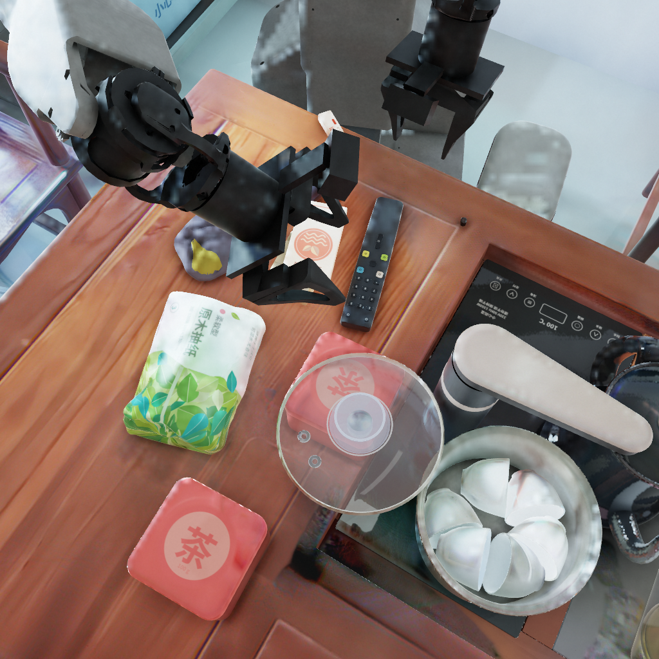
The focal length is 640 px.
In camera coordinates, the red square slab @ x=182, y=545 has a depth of 55.9 centimetres.
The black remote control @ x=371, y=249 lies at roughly 75.3 centimetres from the camera.
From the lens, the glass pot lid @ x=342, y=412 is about 57.2 centimetres away.
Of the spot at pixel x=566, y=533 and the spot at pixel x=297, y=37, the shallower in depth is the spot at pixel x=566, y=533.
